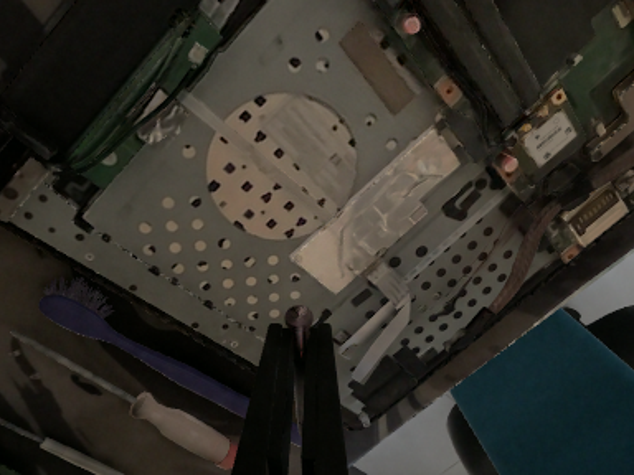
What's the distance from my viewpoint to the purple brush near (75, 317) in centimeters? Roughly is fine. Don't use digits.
Eighteen centimetres.
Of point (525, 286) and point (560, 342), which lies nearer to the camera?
Point (525, 286).
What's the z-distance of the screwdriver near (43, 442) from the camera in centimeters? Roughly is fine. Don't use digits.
Twenty-two centimetres.
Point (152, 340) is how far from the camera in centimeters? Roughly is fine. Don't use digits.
Twenty-one centimetres.
